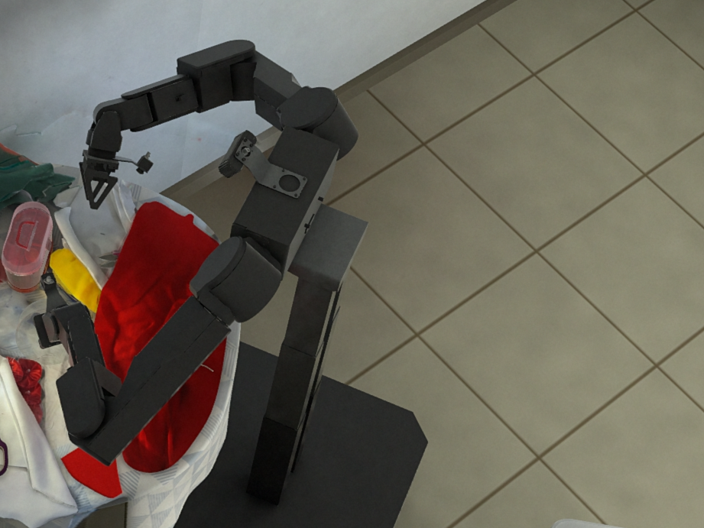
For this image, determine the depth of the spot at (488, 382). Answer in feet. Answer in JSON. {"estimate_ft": 15.1}
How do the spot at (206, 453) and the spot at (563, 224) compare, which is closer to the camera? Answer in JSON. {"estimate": "spot at (206, 453)"}
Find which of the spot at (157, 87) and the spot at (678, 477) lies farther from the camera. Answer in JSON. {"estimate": "spot at (678, 477)"}
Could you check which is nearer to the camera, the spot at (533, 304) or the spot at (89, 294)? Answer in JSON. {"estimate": "spot at (89, 294)"}
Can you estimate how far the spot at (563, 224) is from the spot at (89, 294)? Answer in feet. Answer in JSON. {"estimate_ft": 5.7}
